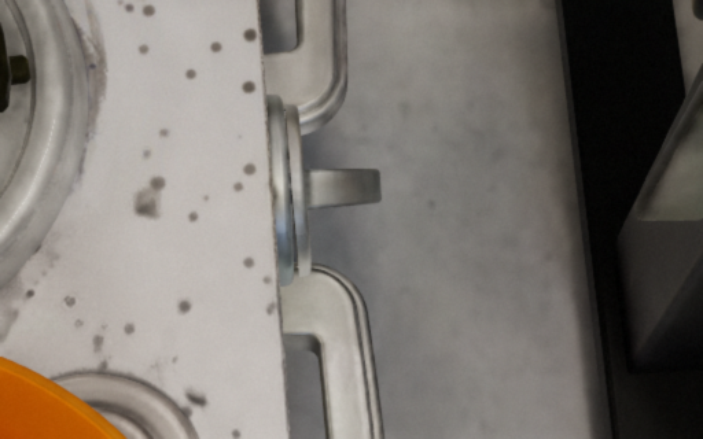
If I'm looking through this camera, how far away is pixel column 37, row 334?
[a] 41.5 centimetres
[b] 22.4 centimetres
[a]

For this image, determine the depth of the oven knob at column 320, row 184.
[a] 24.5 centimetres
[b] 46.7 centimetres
[b]

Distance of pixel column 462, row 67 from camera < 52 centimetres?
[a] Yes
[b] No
[b]

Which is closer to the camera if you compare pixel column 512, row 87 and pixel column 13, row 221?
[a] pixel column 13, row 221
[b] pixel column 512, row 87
[a]

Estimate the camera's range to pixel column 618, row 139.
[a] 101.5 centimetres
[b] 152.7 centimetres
[a]

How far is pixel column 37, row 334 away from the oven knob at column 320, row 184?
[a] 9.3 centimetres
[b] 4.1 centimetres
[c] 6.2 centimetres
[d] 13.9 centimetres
[a]

